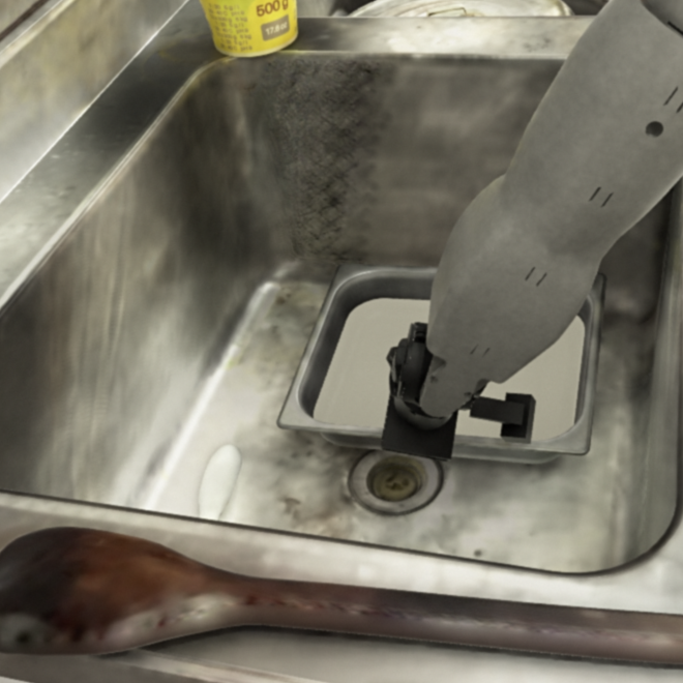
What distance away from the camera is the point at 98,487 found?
3.001 feet

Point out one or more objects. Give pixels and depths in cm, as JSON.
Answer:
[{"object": "wooden spoon", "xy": [145, 578], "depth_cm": 51.3}]

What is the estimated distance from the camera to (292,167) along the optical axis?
3.800ft

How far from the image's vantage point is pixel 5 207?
0.880m

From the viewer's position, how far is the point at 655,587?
496 millimetres

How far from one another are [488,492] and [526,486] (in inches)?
1.51

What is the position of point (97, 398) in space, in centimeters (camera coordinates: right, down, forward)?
(-23.2, 5.5, 90.0)

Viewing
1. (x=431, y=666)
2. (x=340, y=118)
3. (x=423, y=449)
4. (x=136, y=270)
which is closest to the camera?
(x=431, y=666)

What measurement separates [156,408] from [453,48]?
0.504 metres

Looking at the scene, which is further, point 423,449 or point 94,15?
point 94,15

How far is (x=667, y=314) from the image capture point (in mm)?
820

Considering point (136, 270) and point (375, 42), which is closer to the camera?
point (136, 270)

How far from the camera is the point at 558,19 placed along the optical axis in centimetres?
103.5

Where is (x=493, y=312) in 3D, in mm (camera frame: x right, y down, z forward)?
(107, -21, 658)

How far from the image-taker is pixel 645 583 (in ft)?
1.635

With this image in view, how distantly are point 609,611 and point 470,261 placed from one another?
26.1 centimetres

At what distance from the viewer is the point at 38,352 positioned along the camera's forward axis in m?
0.806

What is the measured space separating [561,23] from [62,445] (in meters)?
0.686
